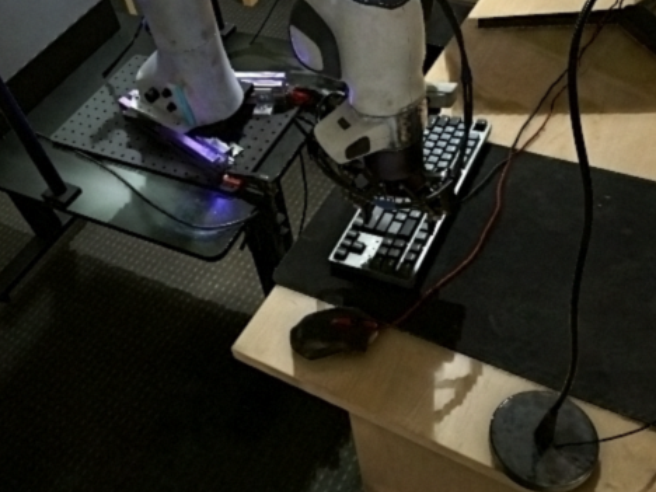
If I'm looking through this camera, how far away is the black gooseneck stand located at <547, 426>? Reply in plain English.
Approximately 0.704 m.
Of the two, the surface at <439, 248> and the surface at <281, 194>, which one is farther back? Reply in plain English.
Probably the surface at <281, 194>.
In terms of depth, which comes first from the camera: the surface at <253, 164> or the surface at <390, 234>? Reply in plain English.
That's the surface at <390, 234>.
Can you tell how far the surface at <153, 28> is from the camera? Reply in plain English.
1.050 m.
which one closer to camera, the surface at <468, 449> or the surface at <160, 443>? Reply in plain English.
That's the surface at <468, 449>.
